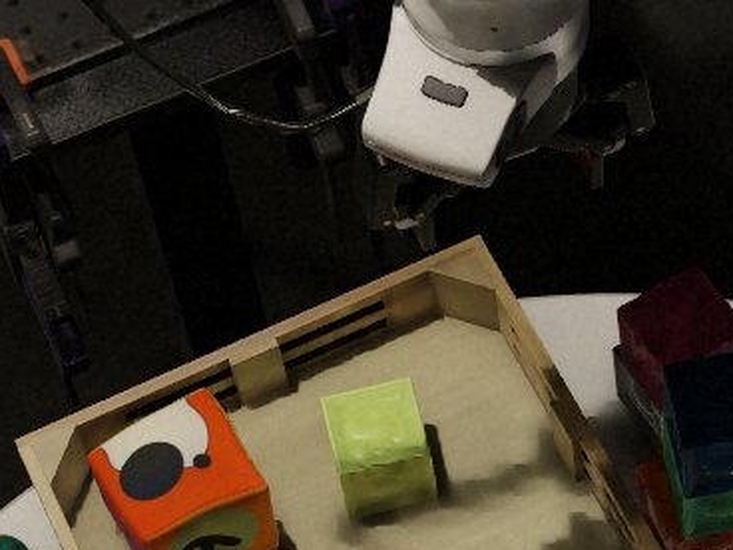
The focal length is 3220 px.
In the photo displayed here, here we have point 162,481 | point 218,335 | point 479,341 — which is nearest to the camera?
point 162,481

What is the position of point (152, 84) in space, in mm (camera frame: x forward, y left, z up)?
(2016, 134, 119)

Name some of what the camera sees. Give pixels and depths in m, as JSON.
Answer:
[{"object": "grey block", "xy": [646, 417], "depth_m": 1.864}, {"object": "blue block", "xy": [722, 403], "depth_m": 1.701}, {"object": "lime green block", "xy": [377, 439], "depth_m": 1.832}, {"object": "orange picture cube", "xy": [224, 517], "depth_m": 1.796}]

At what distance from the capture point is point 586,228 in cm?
284.1

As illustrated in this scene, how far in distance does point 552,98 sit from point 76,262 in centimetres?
60.4

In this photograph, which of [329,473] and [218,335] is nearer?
[329,473]

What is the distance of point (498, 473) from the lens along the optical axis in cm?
186.7

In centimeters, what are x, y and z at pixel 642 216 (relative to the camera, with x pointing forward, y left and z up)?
(284.1, -24.3, 5.2)

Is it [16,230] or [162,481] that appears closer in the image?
[162,481]

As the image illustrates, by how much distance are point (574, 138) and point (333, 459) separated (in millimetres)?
375

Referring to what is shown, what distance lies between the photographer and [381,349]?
1.921m

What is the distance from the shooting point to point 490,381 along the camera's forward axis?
6.237 feet

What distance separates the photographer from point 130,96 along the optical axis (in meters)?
2.013

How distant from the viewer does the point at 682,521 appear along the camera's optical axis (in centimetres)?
178.1

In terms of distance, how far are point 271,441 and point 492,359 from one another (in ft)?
0.459

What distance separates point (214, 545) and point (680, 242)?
1.087 meters

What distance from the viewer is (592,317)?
1.923m

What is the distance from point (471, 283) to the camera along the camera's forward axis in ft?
6.181
